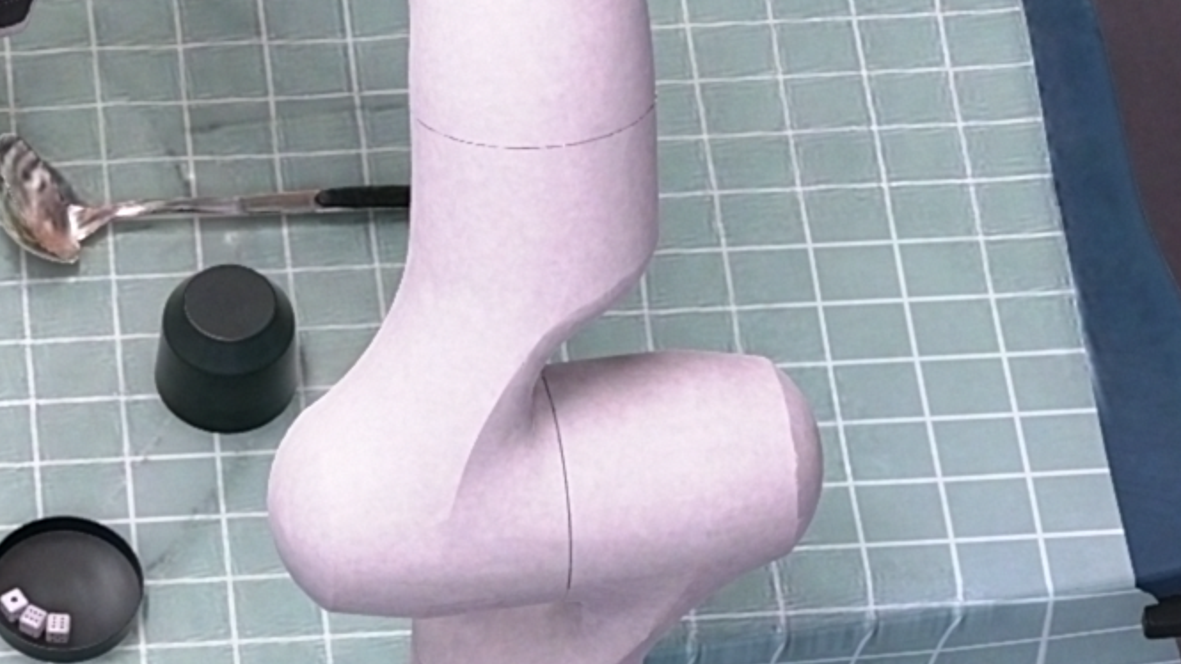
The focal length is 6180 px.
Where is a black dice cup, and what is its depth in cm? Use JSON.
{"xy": [217, 368], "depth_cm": 322.0}
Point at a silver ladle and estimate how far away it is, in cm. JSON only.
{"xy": [15, 199], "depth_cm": 331.9}
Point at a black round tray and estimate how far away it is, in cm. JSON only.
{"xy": [107, 570], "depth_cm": 320.6}
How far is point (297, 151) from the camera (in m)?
3.368
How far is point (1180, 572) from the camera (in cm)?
325.6
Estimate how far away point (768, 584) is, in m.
3.230
